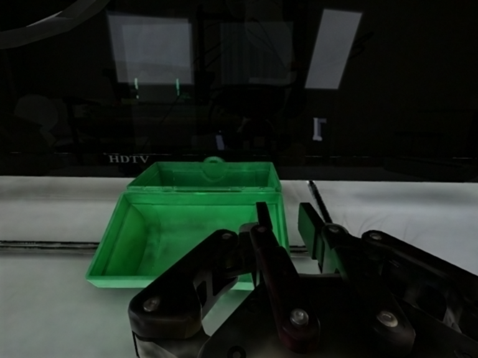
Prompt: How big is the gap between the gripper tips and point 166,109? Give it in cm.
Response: 18.4 centimeters

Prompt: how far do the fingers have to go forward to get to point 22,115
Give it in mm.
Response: 126 millimeters

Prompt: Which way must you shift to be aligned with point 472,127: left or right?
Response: right

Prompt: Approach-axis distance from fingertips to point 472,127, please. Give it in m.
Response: 0.120 meters

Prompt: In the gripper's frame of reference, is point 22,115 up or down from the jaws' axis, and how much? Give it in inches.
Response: up: 2.5 inches

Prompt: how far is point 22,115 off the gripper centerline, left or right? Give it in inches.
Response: left: 11.3 inches

